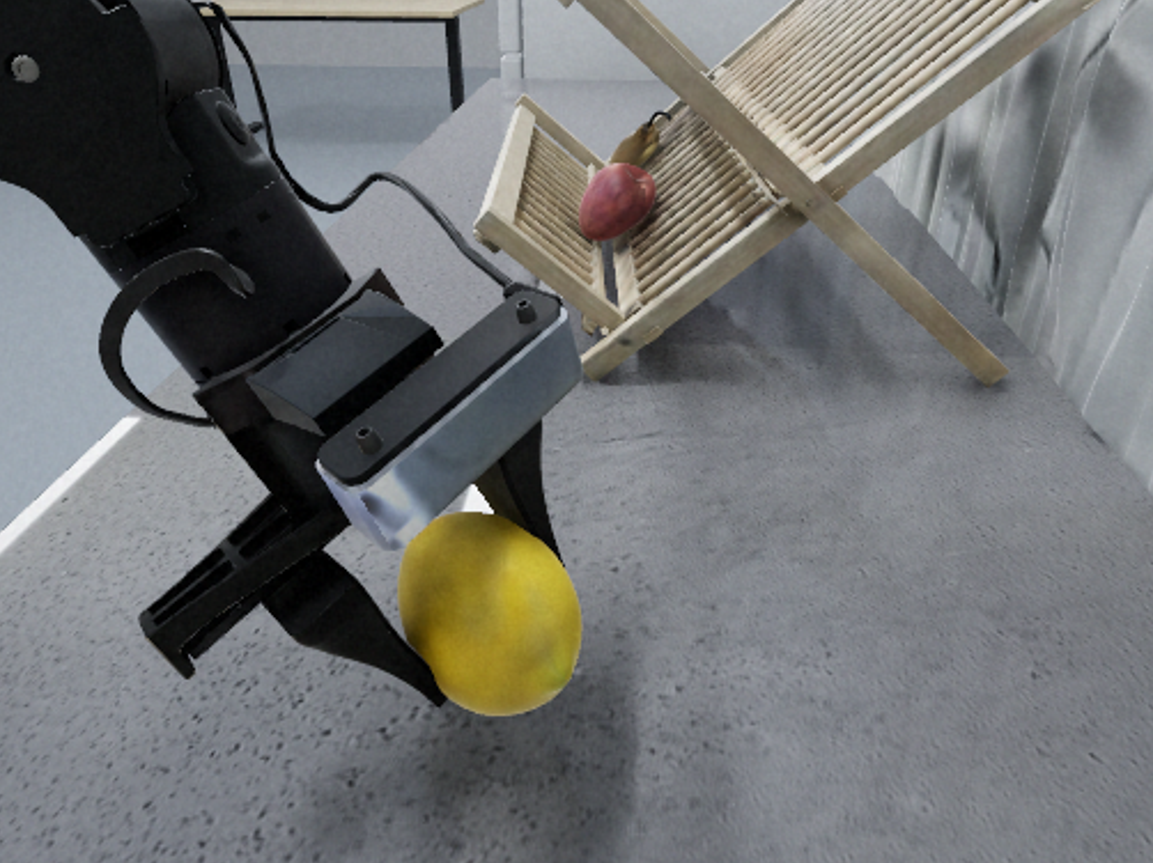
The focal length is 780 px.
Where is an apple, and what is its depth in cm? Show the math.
Position in the image: (609, 189)
Edges: (582, 233), (645, 171)
Apparent size = sqrt((645 - 582)^2 + (233 - 171)^2) = 88 px
Physical size ≈ 7.5 cm
Distance from the camera = focal length * physical size / apparent size = 780 * 7.5 / 88 = 66.5 cm
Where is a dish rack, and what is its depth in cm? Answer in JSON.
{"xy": [547, 187], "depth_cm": 70.3}
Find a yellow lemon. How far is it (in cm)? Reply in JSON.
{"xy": [497, 652], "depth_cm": 25.8}
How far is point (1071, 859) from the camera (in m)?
0.269
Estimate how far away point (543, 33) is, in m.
1.601
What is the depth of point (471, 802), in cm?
28.7
